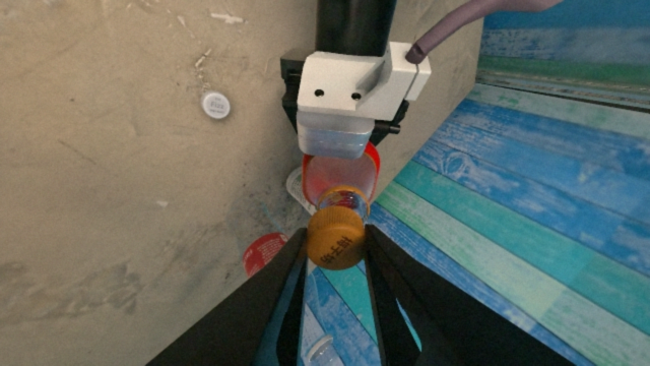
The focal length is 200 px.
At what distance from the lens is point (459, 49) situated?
1.634ft

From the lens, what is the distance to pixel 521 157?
0.528m

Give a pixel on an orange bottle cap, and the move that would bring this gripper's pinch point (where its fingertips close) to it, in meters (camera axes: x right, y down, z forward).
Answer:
[338,228], offset (0.001, -0.007, -0.014)

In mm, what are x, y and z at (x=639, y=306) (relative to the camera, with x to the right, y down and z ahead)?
(558, 219, 348)

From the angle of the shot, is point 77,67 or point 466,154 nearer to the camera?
point 77,67

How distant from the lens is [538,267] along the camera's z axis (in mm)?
423

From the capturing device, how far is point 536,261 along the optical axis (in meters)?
0.428

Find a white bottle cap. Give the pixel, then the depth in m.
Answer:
(207, 102), 0.228 m

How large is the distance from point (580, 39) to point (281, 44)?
0.698 meters

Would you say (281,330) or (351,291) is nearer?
(281,330)

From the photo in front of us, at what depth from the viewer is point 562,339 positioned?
14.49 inches

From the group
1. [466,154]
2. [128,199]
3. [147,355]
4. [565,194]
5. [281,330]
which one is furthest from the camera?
[466,154]

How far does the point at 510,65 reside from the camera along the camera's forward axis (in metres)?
0.593

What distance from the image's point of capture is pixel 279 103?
29.3cm

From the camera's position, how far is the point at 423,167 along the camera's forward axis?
634mm

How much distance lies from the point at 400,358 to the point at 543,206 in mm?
632

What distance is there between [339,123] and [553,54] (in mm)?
774

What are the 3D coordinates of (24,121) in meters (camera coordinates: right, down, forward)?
(-0.259, -0.053, 0.169)

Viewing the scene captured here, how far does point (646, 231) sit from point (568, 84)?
0.375 m
